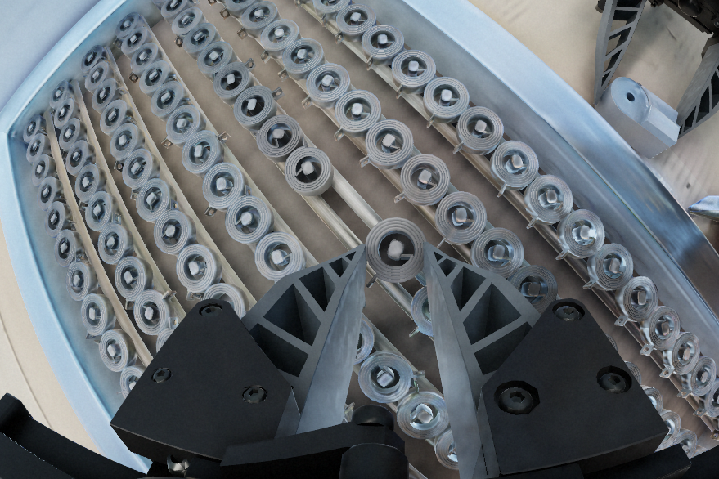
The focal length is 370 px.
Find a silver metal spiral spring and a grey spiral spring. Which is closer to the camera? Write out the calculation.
Silver metal spiral spring: pixel (202, 31), depth: about 17.9 cm
Grey spiral spring: pixel (394, 251), depth: about 11.7 cm
Compare the depths: 11.7 < 17.9
Closer to the camera: grey spiral spring
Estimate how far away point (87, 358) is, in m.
0.13
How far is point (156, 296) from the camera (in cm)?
13.7
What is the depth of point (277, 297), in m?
0.07
